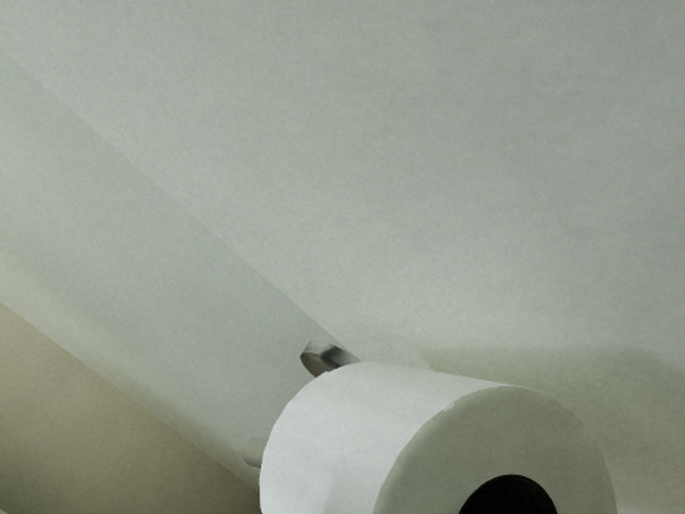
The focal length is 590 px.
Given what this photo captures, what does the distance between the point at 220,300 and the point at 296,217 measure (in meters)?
0.161

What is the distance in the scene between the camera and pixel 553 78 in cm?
14.2

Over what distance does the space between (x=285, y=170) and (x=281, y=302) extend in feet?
0.410

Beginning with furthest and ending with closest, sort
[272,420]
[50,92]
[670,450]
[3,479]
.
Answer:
1. [3,479]
2. [272,420]
3. [50,92]
4. [670,450]

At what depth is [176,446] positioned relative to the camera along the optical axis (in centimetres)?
111.6

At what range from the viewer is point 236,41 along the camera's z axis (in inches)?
7.50

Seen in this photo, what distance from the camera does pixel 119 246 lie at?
42.4 centimetres

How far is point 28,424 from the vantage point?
3.285ft

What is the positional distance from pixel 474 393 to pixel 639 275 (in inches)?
2.48

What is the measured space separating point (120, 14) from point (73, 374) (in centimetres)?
97.8

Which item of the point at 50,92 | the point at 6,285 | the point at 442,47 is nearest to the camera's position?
the point at 442,47

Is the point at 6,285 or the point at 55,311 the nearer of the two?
the point at 55,311

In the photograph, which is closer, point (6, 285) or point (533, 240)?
point (533, 240)

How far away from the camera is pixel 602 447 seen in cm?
27.3

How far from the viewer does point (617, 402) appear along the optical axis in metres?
0.238

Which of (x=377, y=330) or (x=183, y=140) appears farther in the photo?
(x=377, y=330)

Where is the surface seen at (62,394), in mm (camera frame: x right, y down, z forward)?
(-496, 244, 1036)

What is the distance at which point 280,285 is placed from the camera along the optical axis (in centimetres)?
32.5

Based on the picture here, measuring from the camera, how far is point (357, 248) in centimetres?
25.1

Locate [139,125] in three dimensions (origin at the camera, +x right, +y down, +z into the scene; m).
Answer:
(-0.093, -0.060, 0.268)

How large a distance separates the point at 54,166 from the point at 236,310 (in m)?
0.146

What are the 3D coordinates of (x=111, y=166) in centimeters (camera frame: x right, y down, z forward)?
(-12.7, -5.0, 32.0)

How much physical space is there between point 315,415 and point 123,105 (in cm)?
16.0
